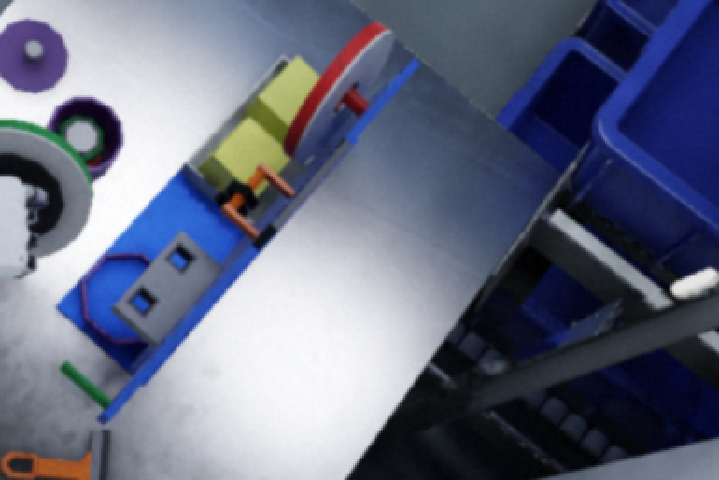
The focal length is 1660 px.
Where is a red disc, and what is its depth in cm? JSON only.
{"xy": [357, 64], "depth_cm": 141.9}
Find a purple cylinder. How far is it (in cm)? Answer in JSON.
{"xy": [30, 49], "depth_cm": 153.8}
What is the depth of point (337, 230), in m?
1.605
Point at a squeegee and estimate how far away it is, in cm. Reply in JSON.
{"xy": [90, 465], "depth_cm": 150.3}
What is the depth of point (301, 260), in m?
1.592
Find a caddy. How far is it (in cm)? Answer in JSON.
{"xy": [193, 236], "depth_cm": 156.5}
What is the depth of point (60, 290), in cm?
153.4
